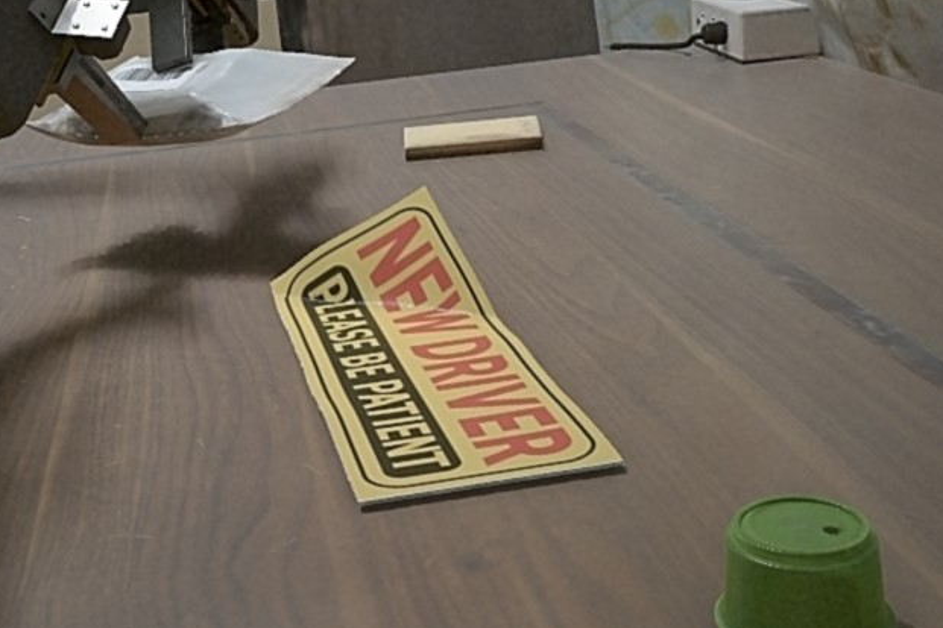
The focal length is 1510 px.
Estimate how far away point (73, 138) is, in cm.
90.2
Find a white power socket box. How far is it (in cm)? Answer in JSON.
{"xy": [747, 38], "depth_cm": 132.4}
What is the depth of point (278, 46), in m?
2.503
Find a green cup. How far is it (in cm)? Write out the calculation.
Pixel: (785, 610)
Opposite edges: (724, 581), (881, 581)
Span in the image = 881 - 724 = 157 px
Actual span ≈ 4.2 cm
Depth = focal length * actual span / span in the image = 1510 * 4.2 / 157 = 40.4 cm
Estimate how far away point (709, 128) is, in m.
1.098
